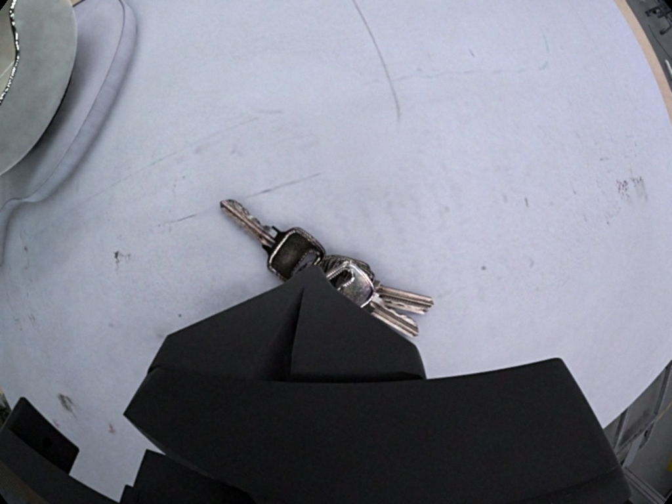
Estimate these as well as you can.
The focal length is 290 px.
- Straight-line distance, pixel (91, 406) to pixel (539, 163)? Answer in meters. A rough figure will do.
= 0.33
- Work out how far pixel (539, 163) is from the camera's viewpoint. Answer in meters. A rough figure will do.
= 0.12
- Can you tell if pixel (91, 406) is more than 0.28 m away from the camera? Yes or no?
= No
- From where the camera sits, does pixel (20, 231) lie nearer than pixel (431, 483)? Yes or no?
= No
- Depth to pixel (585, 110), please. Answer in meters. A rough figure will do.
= 0.12
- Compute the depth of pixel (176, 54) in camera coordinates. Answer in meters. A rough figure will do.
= 0.12
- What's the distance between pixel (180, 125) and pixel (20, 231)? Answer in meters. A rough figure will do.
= 0.17
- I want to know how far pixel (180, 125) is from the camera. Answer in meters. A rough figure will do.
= 0.12
